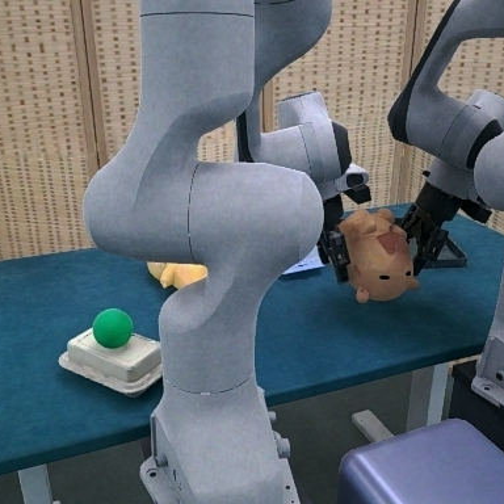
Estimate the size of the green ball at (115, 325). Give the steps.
True size ≈ 6.1 cm
Opposite edges: (98, 343), (127, 314)
Size in pixels = √((127 − 98)² + (343 − 314)²) = 41 px
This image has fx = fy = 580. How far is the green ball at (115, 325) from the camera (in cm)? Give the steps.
Distance from the camera = focal length × true size ÷ size in pixels = 580 × 6.1 ÷ 41 = 86.3 cm
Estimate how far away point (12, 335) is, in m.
1.065
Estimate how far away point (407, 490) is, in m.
0.675
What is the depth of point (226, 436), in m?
0.645
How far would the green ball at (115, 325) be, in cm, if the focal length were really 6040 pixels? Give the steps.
Distance from the camera = focal length × true size ÷ size in pixels = 6040 × 6.1 ÷ 41 = 898.6 cm
